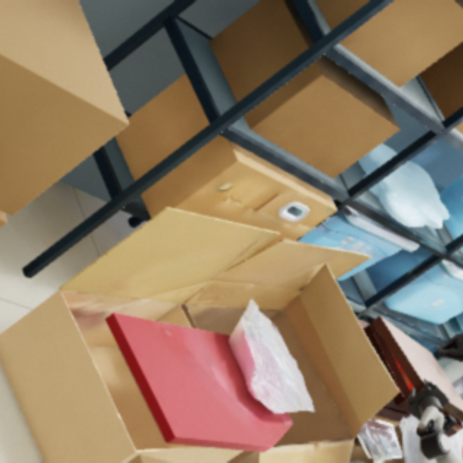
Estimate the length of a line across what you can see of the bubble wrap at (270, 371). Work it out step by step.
Actual size ≈ 28.0 cm
Edge pixels: (245, 311), (287, 412)
Apparent size = √((287 - 245)² + (412 - 311)²) = 109 px
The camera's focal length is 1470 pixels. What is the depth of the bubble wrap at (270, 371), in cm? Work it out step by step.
Depth = focal length · actual size / apparent size = 1470 · 28.0 / 109 = 377.6 cm
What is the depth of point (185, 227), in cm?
334.9
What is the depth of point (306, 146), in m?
3.798
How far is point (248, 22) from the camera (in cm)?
373.2
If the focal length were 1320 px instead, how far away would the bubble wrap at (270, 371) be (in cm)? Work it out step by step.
Depth = focal length · actual size / apparent size = 1320 · 28.0 / 109 = 339.1 cm
